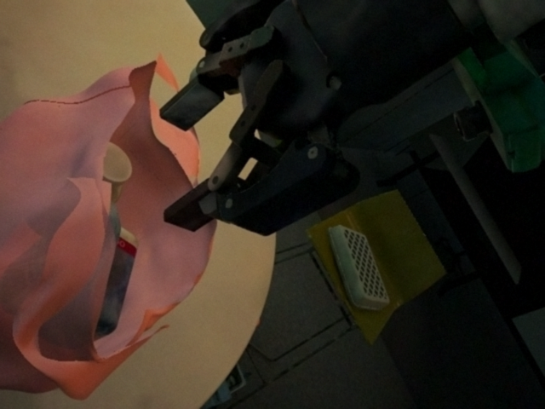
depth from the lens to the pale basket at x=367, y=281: 1.575 meters
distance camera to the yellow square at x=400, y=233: 1.789 meters
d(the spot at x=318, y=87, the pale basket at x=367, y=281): 1.442 meters
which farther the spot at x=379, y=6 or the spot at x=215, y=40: The spot at x=215, y=40
